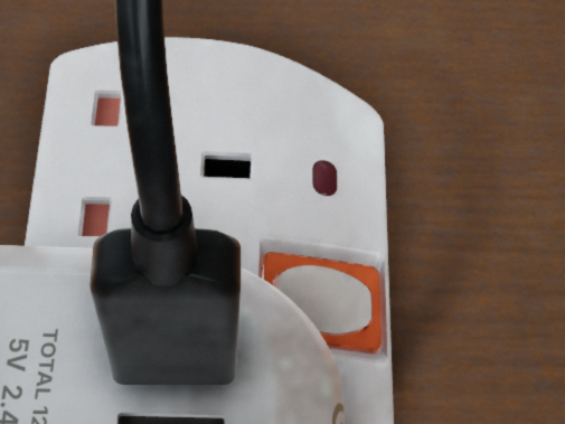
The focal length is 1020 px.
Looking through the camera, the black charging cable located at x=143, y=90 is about 8.5 centimetres away.
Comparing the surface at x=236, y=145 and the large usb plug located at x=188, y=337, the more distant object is the surface at x=236, y=145.
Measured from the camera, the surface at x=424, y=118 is 22.3 centimetres away.
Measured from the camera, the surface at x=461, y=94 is 22.7 centimetres away.
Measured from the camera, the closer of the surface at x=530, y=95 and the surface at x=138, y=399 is the surface at x=138, y=399.
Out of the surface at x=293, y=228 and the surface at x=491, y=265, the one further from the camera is the surface at x=491, y=265.
